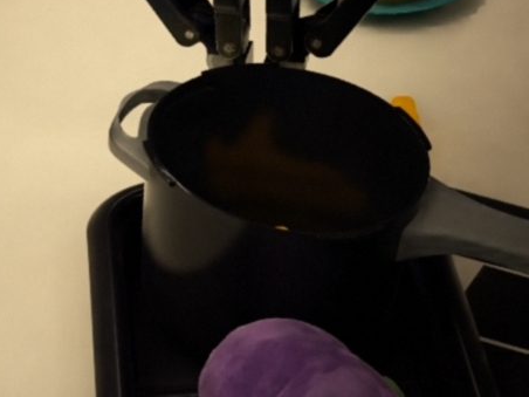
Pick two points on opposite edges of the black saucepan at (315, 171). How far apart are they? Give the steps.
Actual span ≈ 12.8 cm
Edge pixels: (290, 68), (360, 354)
Span in pixels = sqrt((360 - 290)^2 + (354 - 68)^2) = 294 px
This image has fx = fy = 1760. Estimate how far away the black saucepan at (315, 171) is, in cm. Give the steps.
Depth = focal length * actual span / span in pixels = 1760 * 12.8 / 294 = 76.6 cm
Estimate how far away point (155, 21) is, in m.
0.981
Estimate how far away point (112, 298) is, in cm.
71.8
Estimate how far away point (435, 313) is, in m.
0.717
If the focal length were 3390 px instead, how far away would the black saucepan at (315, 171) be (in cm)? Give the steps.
Depth = focal length * actual span / span in pixels = 3390 * 12.8 / 294 = 147.6 cm
